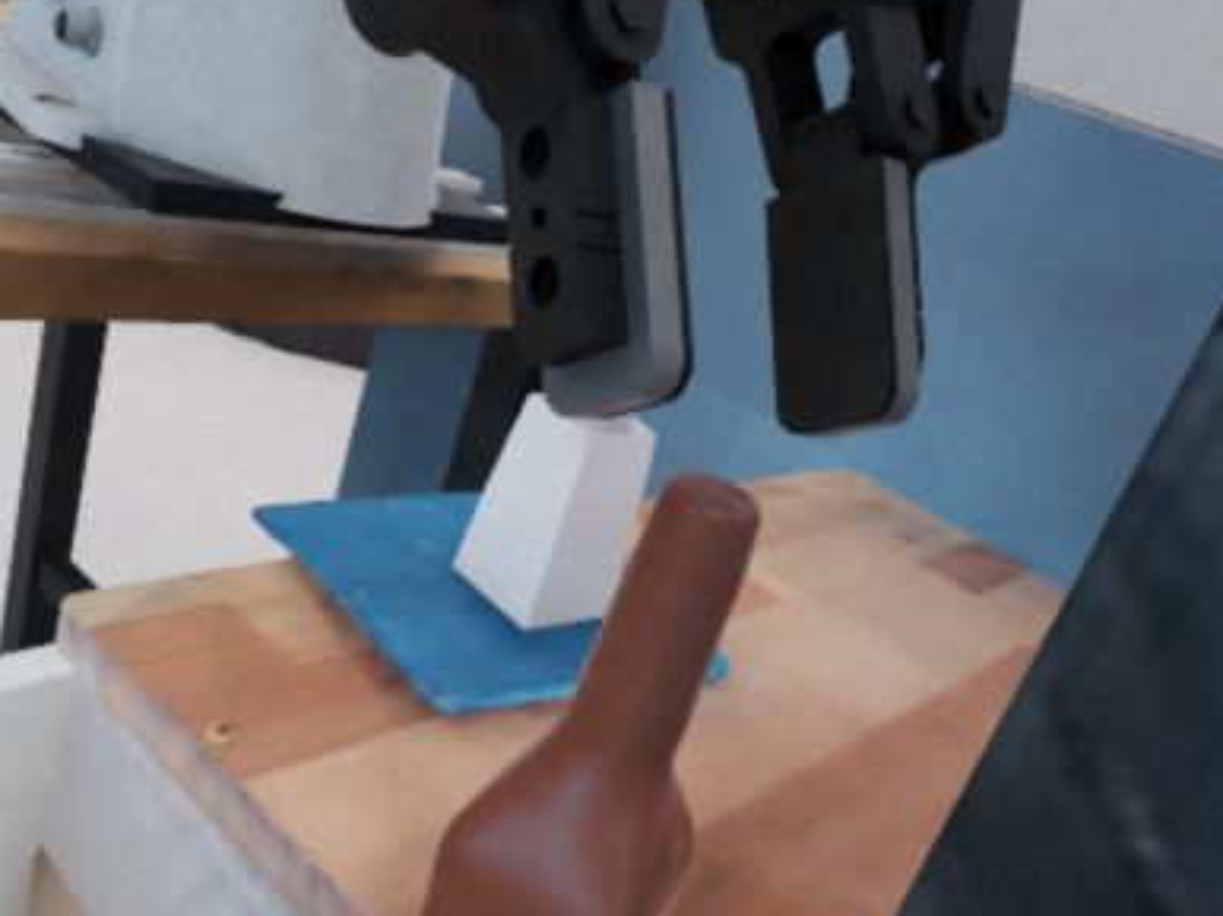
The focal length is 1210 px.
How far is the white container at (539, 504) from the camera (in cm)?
33.2
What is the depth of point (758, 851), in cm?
27.6
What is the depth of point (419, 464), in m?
0.777
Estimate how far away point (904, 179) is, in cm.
17.5
